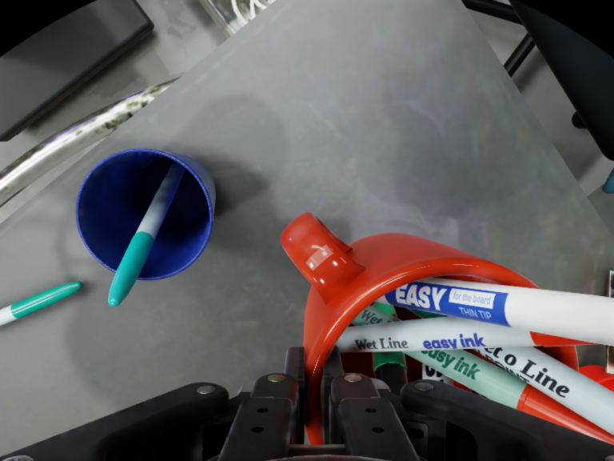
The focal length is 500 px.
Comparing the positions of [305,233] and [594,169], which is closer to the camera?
[305,233]

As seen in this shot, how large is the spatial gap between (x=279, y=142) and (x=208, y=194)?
0.380 feet

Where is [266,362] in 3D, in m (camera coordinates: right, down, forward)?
(-0.033, 0.109, 0.413)

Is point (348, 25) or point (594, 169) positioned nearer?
point (348, 25)

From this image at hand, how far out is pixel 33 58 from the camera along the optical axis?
1032 millimetres

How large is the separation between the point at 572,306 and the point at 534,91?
130.0 centimetres

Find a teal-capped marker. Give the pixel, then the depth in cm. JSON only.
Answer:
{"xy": [169, 186], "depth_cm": 33.7}

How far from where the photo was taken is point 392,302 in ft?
0.62

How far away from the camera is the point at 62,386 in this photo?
0.40m

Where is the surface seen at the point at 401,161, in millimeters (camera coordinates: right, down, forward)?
(74, -54, 391)

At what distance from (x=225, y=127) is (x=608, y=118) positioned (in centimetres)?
71.7

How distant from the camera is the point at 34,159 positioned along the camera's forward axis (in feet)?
1.50

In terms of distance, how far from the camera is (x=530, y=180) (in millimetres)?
404

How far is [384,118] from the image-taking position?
15.10 inches

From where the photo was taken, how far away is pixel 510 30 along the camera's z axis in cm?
123.2

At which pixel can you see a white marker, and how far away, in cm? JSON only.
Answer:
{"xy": [468, 301], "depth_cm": 15.8}

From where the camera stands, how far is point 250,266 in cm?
39.6

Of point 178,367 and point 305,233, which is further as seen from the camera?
point 178,367

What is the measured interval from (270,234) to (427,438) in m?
0.28
